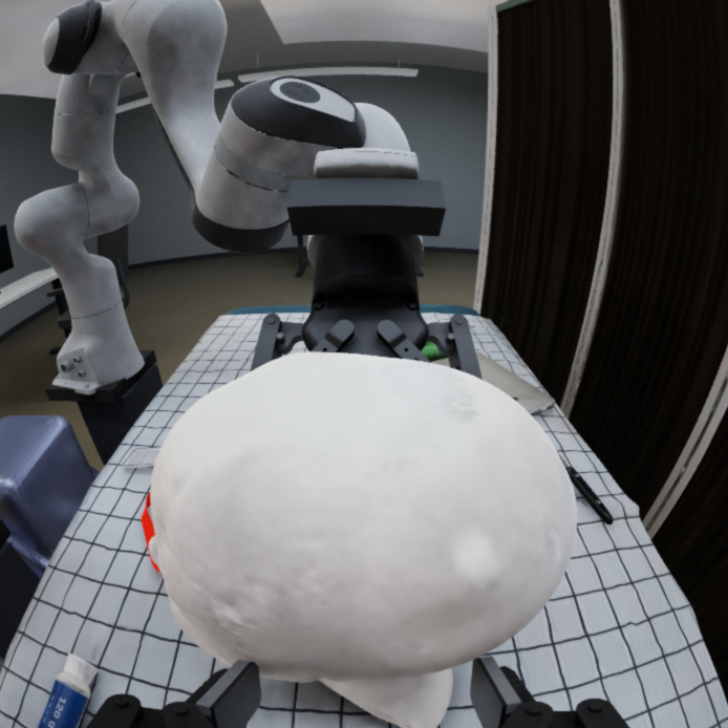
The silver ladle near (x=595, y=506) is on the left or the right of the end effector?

From what I can see, right.

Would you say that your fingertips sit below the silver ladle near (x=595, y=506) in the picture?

Yes.

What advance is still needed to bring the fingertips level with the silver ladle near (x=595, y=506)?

Roughly 27.3 centimetres ahead of the tips.

